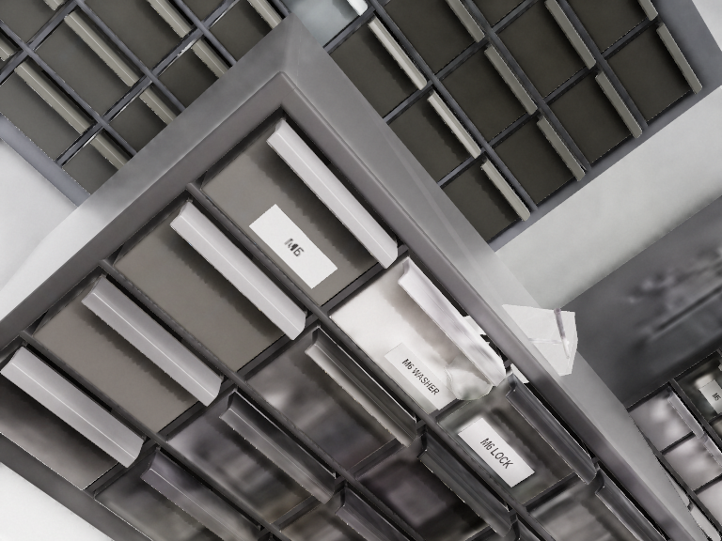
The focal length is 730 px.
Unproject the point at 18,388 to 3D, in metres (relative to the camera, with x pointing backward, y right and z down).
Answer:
(-0.293, -0.138, 0.047)

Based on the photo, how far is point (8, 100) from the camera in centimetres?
45.9

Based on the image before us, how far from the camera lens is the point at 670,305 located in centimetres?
62.5

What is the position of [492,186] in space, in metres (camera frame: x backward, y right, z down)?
(-0.503, 0.091, -0.058)

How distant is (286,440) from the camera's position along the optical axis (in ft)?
1.020

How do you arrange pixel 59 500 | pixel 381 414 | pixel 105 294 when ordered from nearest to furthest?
pixel 105 294
pixel 381 414
pixel 59 500

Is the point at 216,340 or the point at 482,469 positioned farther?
the point at 482,469

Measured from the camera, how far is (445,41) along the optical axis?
45.9cm

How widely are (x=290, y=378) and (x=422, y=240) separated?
0.080m

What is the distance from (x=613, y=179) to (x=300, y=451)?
0.486 m

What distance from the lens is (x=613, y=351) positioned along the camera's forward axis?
0.632m

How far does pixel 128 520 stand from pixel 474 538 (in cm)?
16.2

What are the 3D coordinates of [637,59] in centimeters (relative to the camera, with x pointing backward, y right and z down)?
(-47.1, 17.9, -13.6)

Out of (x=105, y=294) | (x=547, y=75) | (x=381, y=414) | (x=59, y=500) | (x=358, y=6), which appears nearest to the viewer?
(x=105, y=294)

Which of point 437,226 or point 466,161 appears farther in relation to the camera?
point 466,161

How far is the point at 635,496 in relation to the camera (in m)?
0.343

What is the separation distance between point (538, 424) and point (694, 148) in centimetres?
47.7

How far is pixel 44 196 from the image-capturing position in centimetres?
47.3

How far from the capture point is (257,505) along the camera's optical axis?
0.329 meters

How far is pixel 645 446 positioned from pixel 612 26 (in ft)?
0.870

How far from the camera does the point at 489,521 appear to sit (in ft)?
1.075

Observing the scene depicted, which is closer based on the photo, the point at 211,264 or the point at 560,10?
the point at 211,264

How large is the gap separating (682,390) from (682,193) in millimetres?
212
